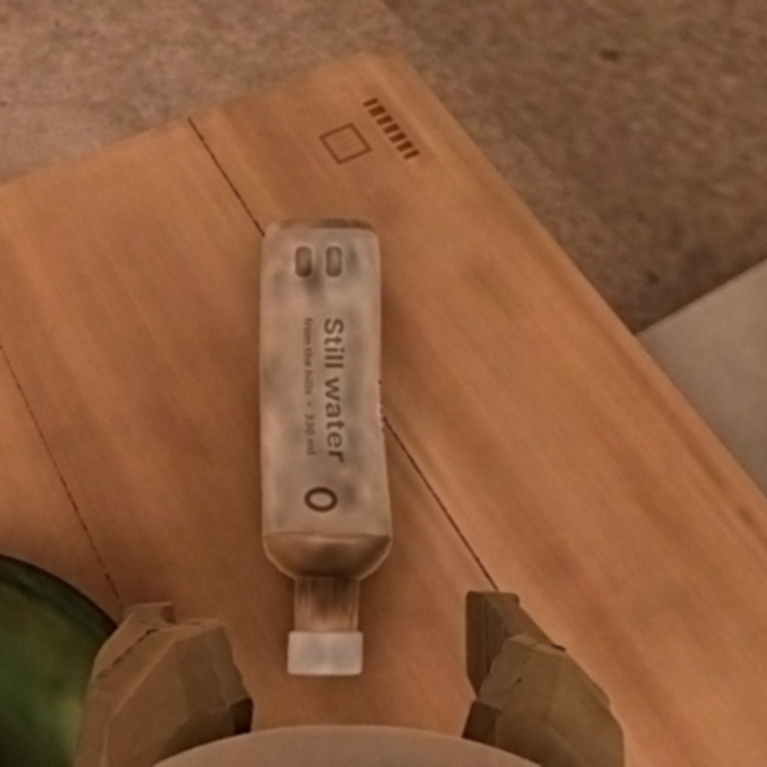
The sideways correction needed to align the end effector with the water bottle at pixel column 329, row 390 is 10 millimeters to the right.
Weighing the spot at pixel column 71, row 448 against the spot at pixel column 360, row 703, the one closer to the hand is the spot at pixel column 360, row 703.
To center on the spot at pixel column 494, row 550, the arm must translate right.
Along where the gripper points, the separation between its tips and the water bottle at pixel column 329, row 390 is 86 millimeters.
The forward distance from the fingertips along the gripper's axis to the spot at pixel column 494, row 550 is 113 millimeters.
